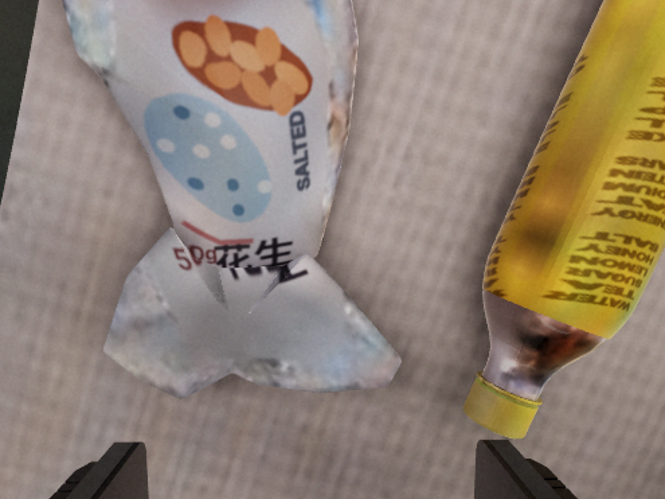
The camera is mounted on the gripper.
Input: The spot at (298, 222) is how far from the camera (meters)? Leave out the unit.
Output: 0.228
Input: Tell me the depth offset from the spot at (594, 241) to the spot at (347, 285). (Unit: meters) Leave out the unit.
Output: 0.054
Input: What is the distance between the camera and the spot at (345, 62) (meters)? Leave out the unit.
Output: 0.229
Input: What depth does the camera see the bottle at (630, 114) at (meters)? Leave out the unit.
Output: 0.201
